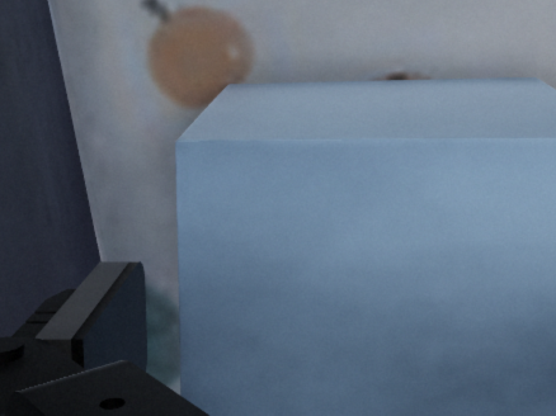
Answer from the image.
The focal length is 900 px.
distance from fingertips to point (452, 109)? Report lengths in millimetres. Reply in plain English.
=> It measures 37 mm.
